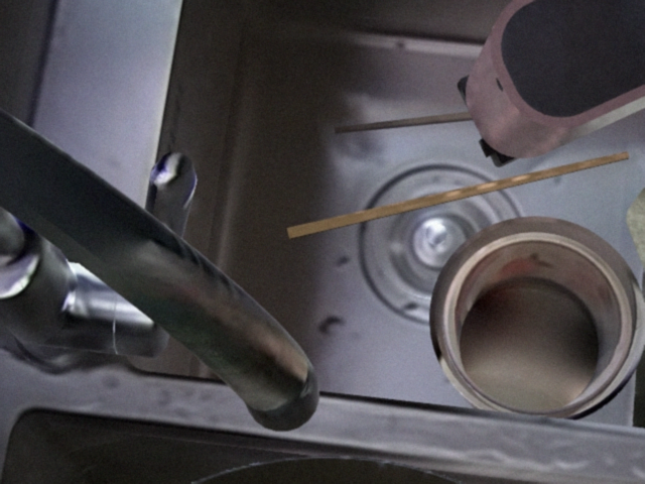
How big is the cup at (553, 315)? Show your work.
Actual size ~ 11.4 cm
Edges: (453, 365), (620, 282)
Size in pixels = sqrt((620 - 453)**2 + (365 - 282)**2) = 186 px
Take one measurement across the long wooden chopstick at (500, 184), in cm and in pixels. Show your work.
Actual size ~ 23.3 cm
Edges: (288, 233), (628, 155)
Size in pixels = sqrt((628 - 288)**2 + (233 - 155)**2) = 349 px
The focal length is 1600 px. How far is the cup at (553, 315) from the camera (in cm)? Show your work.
Distance = focal length * actual size / size in pixels = 1600 * 11.4 / 186 = 98.1 cm
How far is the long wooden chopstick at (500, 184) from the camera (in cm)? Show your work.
Distance = focal length * actual size / size in pixels = 1600 * 23.3 / 349 = 106.8 cm
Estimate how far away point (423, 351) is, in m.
1.04
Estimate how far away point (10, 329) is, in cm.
77.6
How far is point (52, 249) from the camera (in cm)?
72.1
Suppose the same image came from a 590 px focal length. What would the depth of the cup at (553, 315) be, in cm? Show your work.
Distance = focal length * actual size / size in pixels = 590 * 11.4 / 186 = 36.2 cm
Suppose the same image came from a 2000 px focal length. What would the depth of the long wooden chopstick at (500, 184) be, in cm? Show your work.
Distance = focal length * actual size / size in pixels = 2000 * 23.3 / 349 = 133.5 cm
